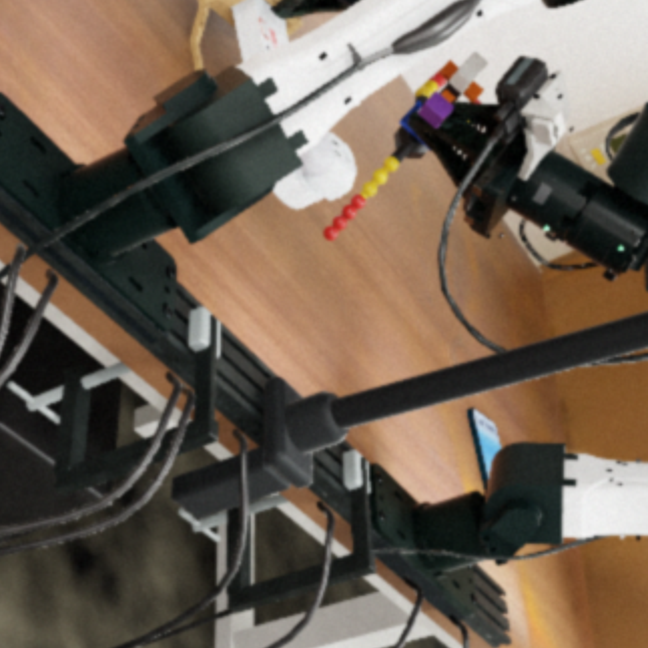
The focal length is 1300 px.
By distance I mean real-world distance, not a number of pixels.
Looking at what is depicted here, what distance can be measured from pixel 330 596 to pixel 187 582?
0.540 metres

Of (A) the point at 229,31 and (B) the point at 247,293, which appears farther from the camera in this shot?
(A) the point at 229,31

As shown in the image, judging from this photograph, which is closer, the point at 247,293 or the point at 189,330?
the point at 189,330

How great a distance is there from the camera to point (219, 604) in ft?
7.564

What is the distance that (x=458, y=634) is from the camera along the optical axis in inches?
51.64

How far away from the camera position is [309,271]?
124.8 cm

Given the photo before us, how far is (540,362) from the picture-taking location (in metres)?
0.921

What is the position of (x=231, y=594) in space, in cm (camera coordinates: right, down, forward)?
(-7.8, 23.0, 110.3)

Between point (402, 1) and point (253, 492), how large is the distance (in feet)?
1.303

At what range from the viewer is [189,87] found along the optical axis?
0.814m

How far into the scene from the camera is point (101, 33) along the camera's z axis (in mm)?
1035

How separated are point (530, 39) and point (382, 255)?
1.512 ft

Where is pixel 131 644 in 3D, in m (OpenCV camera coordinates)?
(-0.145, 0.241, 0.971)

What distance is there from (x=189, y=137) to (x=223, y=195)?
0.044 metres

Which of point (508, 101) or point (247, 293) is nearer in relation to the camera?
point (508, 101)

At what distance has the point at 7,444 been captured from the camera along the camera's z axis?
129.1 centimetres

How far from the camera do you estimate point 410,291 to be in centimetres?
149.1
